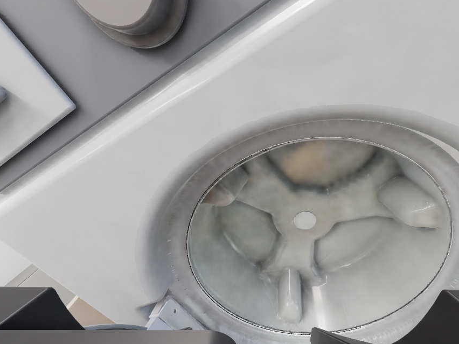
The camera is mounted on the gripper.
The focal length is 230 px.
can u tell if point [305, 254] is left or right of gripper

right

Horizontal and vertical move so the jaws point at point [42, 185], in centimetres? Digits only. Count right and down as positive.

-12.8, -9.0

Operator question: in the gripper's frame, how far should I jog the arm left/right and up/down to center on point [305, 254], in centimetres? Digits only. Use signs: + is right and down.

+6.6, +3.7

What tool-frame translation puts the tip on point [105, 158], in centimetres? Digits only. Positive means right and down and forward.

-8.0, -10.8, +2.1

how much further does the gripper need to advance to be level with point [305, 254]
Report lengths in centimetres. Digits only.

14.8

